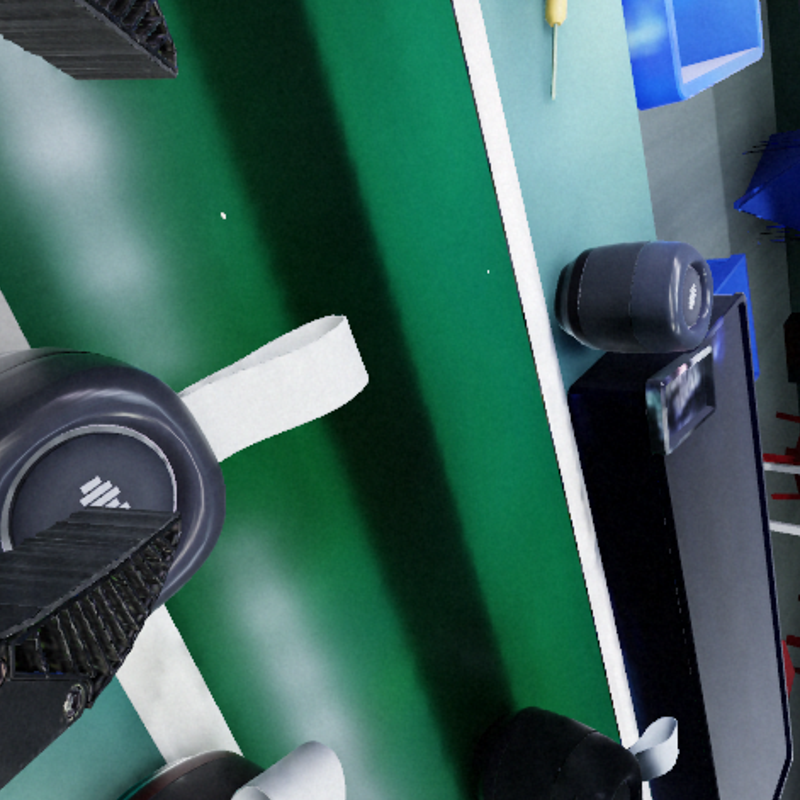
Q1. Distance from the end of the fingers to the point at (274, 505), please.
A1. 32.1 centimeters

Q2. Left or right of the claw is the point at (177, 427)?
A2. left

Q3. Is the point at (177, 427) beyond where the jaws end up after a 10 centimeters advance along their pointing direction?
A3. no

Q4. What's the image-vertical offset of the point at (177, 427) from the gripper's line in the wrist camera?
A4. 5.1 centimeters down

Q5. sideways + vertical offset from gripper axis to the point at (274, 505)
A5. 7.4 centimeters left; 14.6 centimeters down

